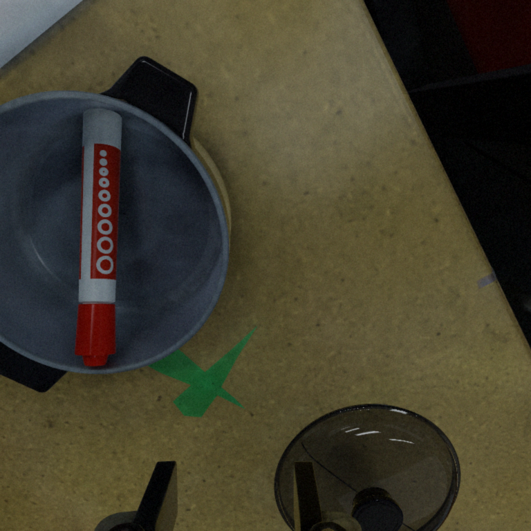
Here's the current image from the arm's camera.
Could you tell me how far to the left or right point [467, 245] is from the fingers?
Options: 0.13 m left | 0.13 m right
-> 0.13 m right
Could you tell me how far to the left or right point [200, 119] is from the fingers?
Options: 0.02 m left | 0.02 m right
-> 0.02 m left
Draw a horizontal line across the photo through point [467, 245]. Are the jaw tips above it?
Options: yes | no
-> no
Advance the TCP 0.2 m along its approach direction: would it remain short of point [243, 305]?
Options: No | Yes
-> No
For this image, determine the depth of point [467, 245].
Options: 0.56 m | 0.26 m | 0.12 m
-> 0.26 m
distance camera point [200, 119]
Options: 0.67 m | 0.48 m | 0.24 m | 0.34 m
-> 0.24 m
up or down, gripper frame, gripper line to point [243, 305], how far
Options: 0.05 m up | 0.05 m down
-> 0.05 m up
